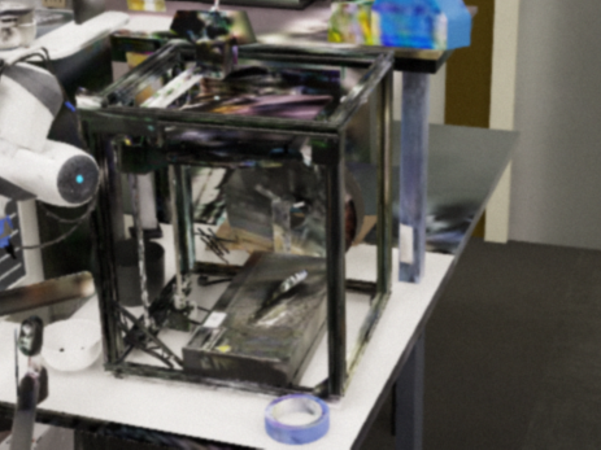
1. What's the length of the vector from the blue box at column 439, row 7 to the metal pot at column 7, row 33?
A. 0.39 metres
B. 0.21 metres
C. 0.73 metres
C. 0.73 metres
2. How wide must the gripper open to fit around the blue tape roll?
A. 0.30 metres
B. 0.17 metres
C. 0.53 metres
D. 0.10 metres
D. 0.10 metres
3. camera to the blue box at column 439, row 7 distance pls
A. 14.16 metres
B. 7.57 metres
C. 4.05 metres
D. 2.17 metres
D. 2.17 metres
4. In this picture, how far from the camera is the metal pot at column 7, row 33?
A. 3.15 metres
B. 2.08 metres
C. 7.22 metres
D. 4.77 metres
B. 2.08 metres
5. What depth would a depth sensor at the camera report for the blue tape roll?
A. 4.00 metres
B. 2.02 metres
C. 1.02 metres
B. 2.02 metres
